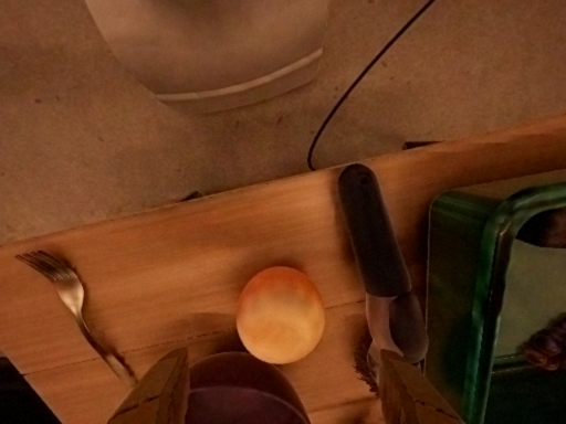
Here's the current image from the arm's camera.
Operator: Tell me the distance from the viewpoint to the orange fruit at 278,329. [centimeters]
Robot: 14.4 centimeters
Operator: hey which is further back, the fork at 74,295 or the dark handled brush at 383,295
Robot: The fork
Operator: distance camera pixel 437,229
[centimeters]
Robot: 17.1 centimeters
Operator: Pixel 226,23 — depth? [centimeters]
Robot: 28.1 centimeters
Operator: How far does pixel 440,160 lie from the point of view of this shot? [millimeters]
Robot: 173 millimeters
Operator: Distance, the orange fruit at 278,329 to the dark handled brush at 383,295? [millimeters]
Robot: 83 millimeters
